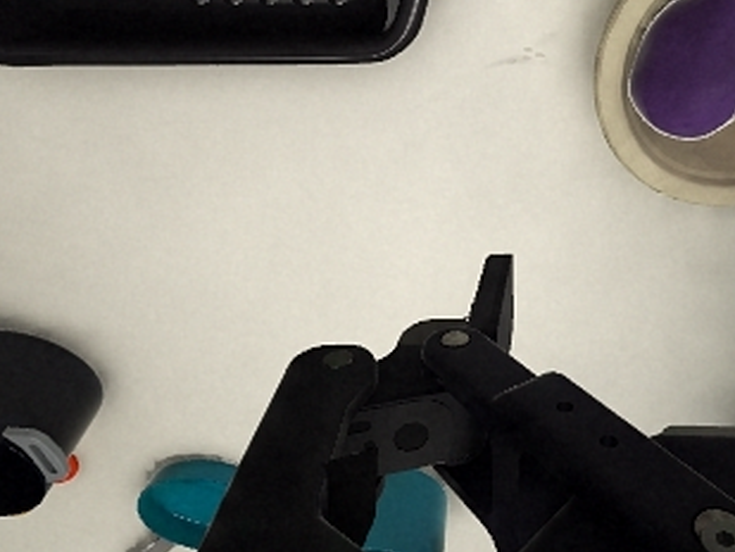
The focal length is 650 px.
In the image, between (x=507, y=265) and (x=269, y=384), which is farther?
(x=269, y=384)

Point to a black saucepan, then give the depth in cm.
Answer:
[3,462], 60.5 cm

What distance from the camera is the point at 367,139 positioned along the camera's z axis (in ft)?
1.291

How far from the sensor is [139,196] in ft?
1.505

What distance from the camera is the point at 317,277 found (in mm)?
475

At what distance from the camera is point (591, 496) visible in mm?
79

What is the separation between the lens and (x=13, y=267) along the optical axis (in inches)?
20.59

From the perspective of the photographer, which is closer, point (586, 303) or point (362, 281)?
point (586, 303)

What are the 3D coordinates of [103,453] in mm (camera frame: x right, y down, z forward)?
(-206, 146, 658)

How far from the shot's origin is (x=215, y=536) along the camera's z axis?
85 mm

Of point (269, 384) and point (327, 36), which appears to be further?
point (269, 384)

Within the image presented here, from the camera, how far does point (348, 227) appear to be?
0.440 m

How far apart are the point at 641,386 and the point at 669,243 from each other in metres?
0.144

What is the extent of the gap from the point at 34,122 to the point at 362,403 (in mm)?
391

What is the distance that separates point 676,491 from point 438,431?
0.048 metres

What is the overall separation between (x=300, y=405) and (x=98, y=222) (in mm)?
409

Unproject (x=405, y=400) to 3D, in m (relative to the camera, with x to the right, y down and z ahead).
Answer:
(0.008, 0.020, 0.112)

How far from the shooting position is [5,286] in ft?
1.762
